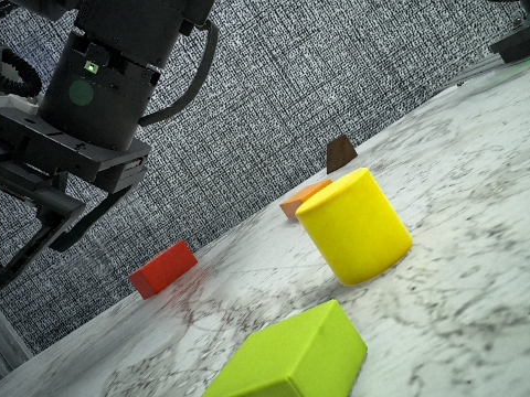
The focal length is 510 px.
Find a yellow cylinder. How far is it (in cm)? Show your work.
Pixel: (362, 228)
Edge pixels: (327, 186), (384, 272)
Apparent size = √((384 − 327)² + (272 − 186)²) = 103 px
Real size ≈ 3.6 cm
Depth = focal length × real size ÷ apparent size = 510 × 3.6 ÷ 103 = 17.8 cm
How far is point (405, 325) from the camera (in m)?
0.12
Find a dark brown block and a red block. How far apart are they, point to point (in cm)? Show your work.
Dark brown block: pixel (340, 151), depth ≈ 54.9 cm
Red block: pixel (149, 272), depth ≈ 50.1 cm
Difference across the image ≈ 22.6 cm
Depth difference = 54.9 − 50.1 = 4.8 cm
Total distance = √(difference across the image² + depth difference²) = √(22.6² + 4.8²) = 23.1 cm
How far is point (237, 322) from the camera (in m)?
0.22
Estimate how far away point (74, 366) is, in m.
0.40
